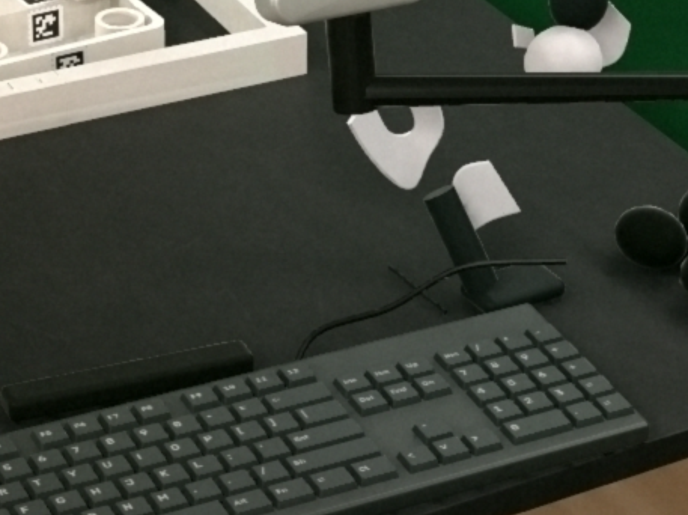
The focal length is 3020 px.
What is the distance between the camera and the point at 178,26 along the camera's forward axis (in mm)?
2059

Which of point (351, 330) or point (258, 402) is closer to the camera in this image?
point (258, 402)

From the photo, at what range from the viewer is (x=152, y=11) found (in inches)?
78.94

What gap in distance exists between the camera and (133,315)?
172.3 cm

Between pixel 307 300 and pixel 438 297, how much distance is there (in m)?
0.076

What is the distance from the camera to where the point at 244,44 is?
1967mm

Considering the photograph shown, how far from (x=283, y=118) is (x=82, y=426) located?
0.414 meters

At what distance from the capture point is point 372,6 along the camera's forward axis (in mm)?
1530

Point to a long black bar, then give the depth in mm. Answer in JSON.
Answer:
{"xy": [39, 396], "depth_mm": 1621}

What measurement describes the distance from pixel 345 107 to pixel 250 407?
0.569ft

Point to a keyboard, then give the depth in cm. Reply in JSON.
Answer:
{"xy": [15, 491], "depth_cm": 153.0}

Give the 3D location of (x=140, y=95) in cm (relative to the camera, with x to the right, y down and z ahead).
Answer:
(-13.1, -10.4, 194.4)

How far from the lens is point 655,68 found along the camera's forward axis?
3.126 m

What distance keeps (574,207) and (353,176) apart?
0.458 ft

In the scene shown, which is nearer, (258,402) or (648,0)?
(258,402)

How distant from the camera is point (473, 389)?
1622 millimetres

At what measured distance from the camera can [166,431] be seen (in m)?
1.586

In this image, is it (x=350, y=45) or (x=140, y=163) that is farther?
(x=140, y=163)

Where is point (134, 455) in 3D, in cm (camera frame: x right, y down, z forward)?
(-10.8, 10.2, 156.0)
